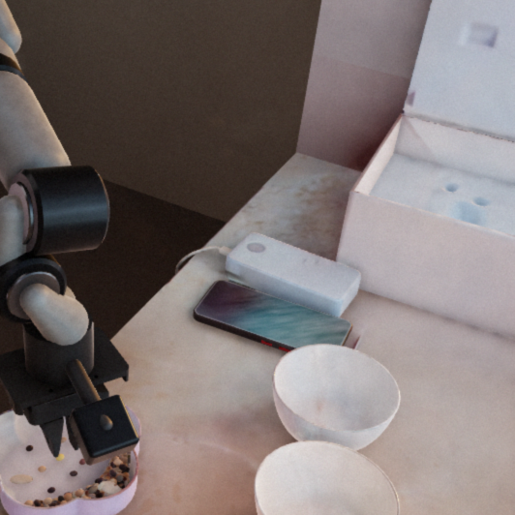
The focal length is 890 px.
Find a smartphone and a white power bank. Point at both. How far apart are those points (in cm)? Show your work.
Smartphone: at (286, 319), depth ≈ 97.7 cm
White power bank: at (330, 289), depth ≈ 99.3 cm
Difference across the image ≈ 6.2 cm
Depth difference = 99.3 − 97.7 = 1.6 cm
Total distance = √(difference across the image² + depth difference²) = √(6.2² + 1.6²) = 6.4 cm
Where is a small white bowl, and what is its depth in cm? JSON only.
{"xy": [294, 512], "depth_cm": 77.5}
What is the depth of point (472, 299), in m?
0.985
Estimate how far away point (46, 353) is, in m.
0.704
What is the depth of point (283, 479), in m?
0.779
